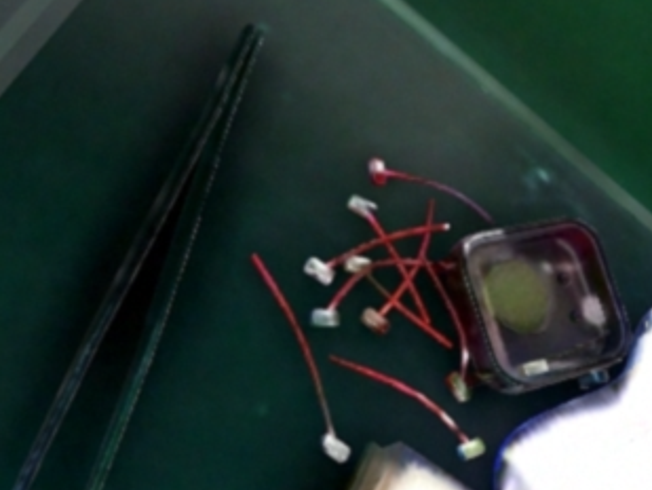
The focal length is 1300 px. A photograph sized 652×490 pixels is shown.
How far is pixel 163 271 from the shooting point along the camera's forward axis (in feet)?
0.843

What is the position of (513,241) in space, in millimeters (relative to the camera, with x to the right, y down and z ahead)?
(44, -1, 301)

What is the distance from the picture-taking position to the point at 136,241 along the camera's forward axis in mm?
255

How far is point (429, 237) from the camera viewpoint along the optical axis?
0.953 ft

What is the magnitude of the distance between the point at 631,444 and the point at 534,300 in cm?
4.0

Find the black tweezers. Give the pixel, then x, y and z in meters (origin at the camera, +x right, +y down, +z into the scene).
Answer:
[231,77], at (-0.019, -0.034, 0.271)

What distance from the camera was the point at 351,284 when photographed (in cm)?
27.7

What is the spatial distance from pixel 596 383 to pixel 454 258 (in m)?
0.045

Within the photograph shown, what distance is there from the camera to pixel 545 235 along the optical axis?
307 mm

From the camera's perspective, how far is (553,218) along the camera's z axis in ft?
0.995

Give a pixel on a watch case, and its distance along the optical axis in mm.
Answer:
(553, 317), 303 mm

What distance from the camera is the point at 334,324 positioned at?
27.2cm

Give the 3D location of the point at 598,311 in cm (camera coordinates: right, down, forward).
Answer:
(6.5, 1.6, 30.8)

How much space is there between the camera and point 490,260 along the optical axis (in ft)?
0.980
